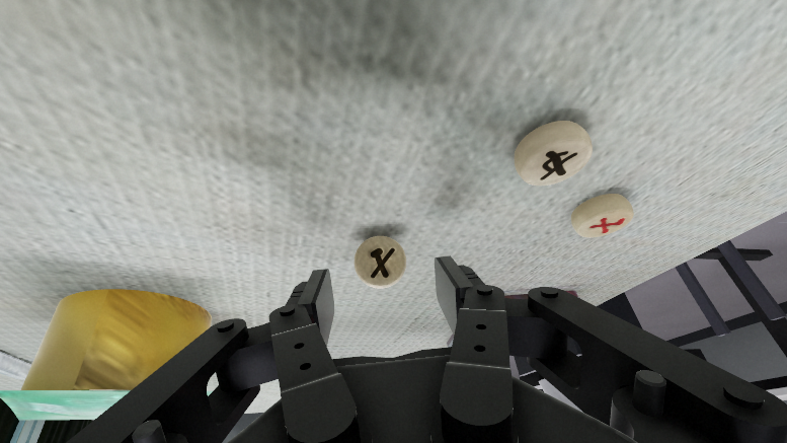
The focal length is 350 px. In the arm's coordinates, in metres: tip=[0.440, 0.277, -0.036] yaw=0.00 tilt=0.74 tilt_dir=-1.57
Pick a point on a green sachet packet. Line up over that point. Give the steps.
Green sachet packet: pixel (37, 408)
Where the gripper would land: (380, 247)
Gap right in the picture ≈ -0.191 m
Gap up in the picture ≈ -0.051 m
Picture right, in the arm's axes = (cos(yaw), sin(yaw)) = (cos(0.00), sin(0.00)) = (1.000, 0.000)
Picture up, in the arm's axes = (-sin(yaw), cos(yaw)) = (0.000, 1.000)
Move = gap right × picture right + gap up × picture up = -0.191 × (1.000, 0.000) + (-0.051) × (0.000, 1.000) = (-0.191, -0.051) m
Goal = tip + move = (0.440, 0.277) + (-0.191, -0.051) = (0.249, 0.226) m
Distance to move = √((-0.191)² + (-0.051)²) = 0.198 m
Lined up before the move (within 0.02 m)? 0.198 ≥ 0.02, so no
